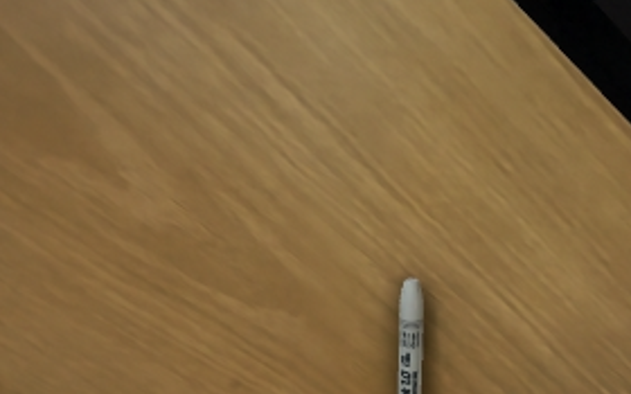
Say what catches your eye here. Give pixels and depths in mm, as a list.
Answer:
- pen (411, 296): 144 mm

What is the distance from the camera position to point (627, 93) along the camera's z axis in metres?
0.680

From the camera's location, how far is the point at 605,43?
2.276ft

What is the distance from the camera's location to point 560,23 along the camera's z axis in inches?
28.73

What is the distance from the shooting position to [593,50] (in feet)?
2.305
